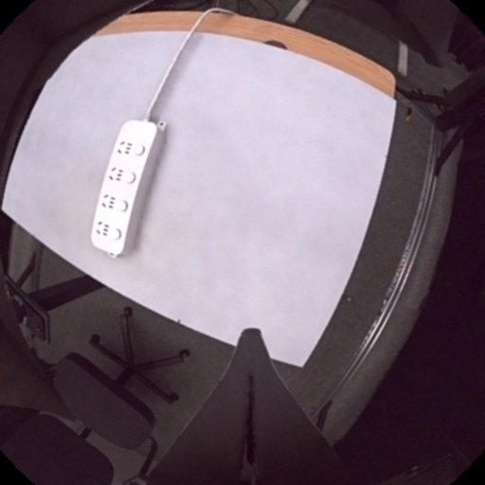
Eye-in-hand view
Under 500mm from my fingertips to the white power strip at (139,141)?

yes

Across and up/down, how far is the point at (266,164) from where the TCP is pointing?

right: 26mm, up: 45mm

Would you say the point at (187,117) is less than 600mm from the gripper's fingertips?

yes

Please give the horizontal and the vertical move that line up the jaws with the point at (279,67).

right: 53mm, up: 212mm

What forward distance along the gripper's axis separates the fingertips from the point at (266,164)?

250mm

